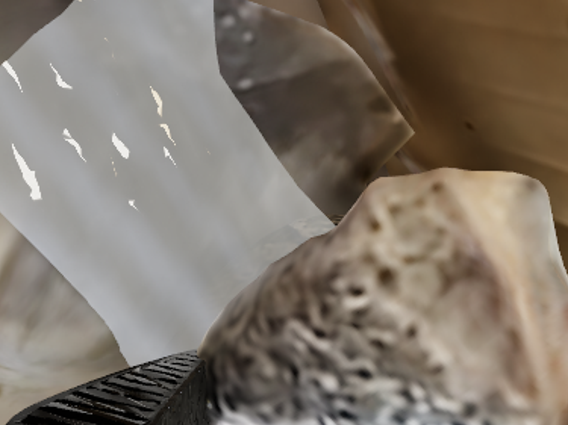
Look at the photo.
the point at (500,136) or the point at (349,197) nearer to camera The point at (500,136)
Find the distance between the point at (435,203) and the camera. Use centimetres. Approx. 16.4 cm
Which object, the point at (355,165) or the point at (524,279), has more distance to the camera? The point at (355,165)
